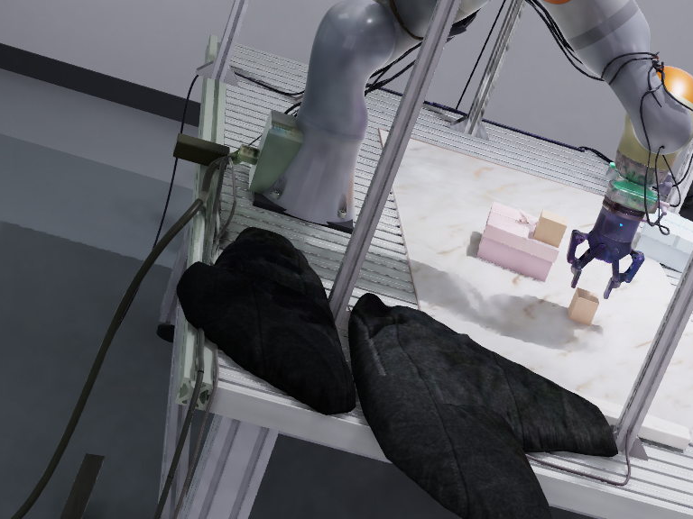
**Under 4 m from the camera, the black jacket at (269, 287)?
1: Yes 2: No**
1: Yes

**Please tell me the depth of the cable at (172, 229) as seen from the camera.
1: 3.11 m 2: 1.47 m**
1: 3.11 m

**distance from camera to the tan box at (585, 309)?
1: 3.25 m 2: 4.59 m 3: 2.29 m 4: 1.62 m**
1: 3.25 m

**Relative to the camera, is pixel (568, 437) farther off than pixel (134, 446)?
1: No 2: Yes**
1: No

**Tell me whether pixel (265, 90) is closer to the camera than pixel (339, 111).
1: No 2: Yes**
1: No

